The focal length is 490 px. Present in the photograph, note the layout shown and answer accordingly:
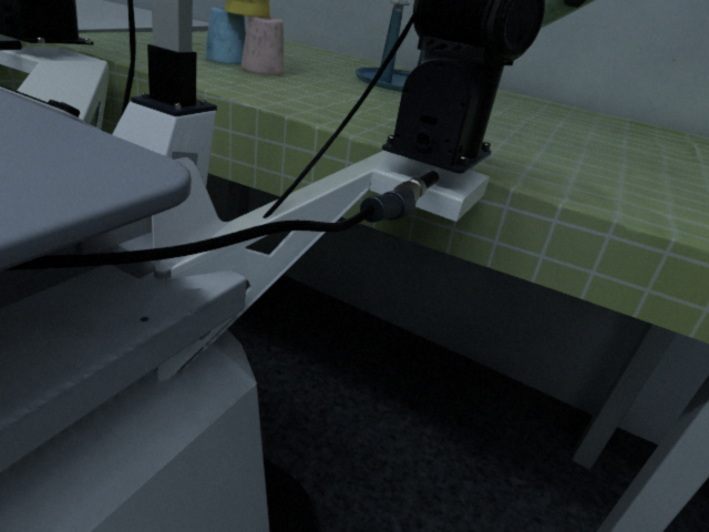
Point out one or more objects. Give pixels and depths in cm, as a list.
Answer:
- pink cup (258, 52): 80.4 cm

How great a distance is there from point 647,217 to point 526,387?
87.5 cm

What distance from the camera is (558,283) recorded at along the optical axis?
1.690 ft

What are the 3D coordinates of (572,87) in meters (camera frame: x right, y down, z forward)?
(0.424, -0.350, 0.981)

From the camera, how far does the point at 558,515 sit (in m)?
1.055

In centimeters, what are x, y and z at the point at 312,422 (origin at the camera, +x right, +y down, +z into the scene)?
(-9.9, 37.1, 115.1)

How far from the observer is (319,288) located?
1.502 m

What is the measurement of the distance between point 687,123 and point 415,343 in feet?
2.596

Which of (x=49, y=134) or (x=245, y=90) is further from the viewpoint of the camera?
(x=245, y=90)

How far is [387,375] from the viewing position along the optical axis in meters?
1.336

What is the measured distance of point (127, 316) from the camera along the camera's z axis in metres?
0.358

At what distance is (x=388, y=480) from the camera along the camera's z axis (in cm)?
105.4

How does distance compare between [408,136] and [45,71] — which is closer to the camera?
[408,136]

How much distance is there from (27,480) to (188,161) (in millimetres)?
331

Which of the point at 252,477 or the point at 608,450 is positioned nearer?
the point at 252,477

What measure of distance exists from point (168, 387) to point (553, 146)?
0.573 meters

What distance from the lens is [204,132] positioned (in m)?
0.549

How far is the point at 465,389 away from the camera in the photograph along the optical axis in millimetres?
1340
